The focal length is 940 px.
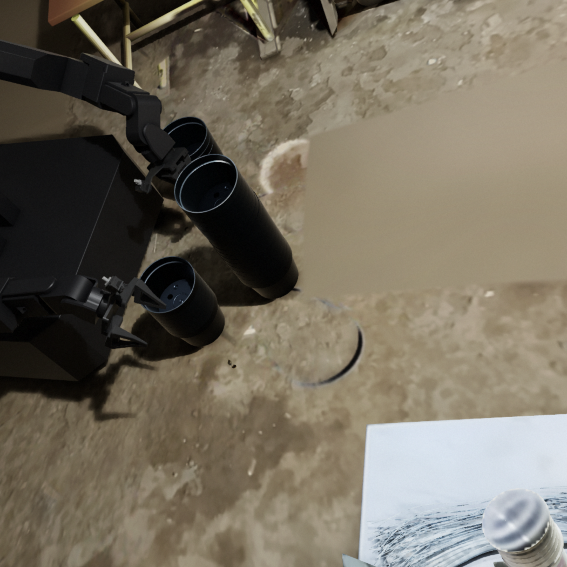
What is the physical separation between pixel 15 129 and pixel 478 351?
1.77 meters

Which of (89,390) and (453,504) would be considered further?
(89,390)

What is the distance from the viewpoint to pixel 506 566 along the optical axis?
1.34m

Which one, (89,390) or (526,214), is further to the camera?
(89,390)

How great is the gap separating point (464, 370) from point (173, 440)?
0.68 m

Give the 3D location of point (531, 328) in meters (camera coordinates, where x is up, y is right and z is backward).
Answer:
(-0.092, 0.506, -1.929)

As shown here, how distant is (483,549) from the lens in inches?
54.44

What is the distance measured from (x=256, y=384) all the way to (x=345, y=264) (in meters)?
0.35

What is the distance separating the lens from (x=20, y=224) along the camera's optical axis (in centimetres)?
237.6

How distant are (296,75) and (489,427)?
1.41 meters

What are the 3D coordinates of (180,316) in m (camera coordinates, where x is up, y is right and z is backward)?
(-0.074, -0.228, -2.076)

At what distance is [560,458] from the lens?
4.675ft

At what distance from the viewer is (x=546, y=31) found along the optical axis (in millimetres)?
2335

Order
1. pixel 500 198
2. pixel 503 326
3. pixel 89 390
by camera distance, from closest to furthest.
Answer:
pixel 503 326, pixel 500 198, pixel 89 390

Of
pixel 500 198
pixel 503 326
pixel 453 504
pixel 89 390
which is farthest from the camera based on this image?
pixel 89 390

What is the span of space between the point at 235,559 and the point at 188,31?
1693 mm

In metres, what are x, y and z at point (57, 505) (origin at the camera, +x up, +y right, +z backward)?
(-0.517, -0.526, -2.165)

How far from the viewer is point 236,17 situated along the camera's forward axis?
2859mm

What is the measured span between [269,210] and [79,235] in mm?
481

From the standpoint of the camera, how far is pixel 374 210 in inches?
88.70

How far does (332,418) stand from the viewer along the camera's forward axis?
2.00 m

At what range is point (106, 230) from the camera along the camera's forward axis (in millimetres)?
2299

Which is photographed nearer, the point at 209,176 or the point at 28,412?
the point at 209,176
